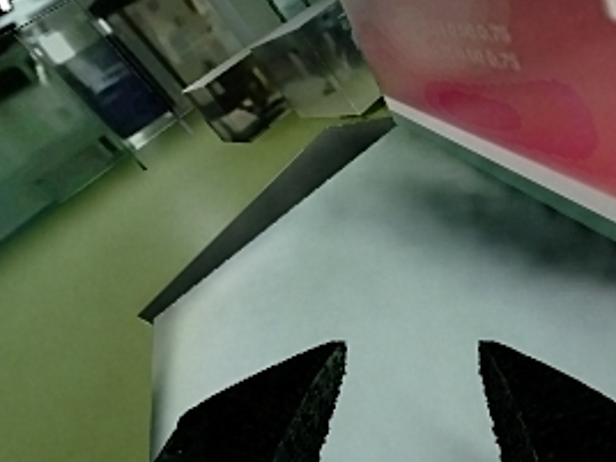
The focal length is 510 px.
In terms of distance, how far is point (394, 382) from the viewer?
0.836ft

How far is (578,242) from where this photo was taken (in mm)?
233

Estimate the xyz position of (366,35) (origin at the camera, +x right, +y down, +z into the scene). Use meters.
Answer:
(0.053, -0.167, 0.413)

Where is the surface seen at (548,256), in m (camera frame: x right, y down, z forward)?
(0.123, 0.013, 0.240)

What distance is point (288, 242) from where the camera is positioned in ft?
1.44

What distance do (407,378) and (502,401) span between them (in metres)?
0.12

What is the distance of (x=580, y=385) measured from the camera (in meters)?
0.12

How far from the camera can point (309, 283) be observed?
0.37 meters

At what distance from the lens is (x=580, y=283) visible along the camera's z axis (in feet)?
0.71

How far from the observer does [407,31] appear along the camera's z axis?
317 mm

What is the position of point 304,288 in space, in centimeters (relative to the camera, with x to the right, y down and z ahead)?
(0.5, 3.6, 37.0)

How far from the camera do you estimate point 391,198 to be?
0.38 m

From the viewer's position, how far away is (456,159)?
36.4cm
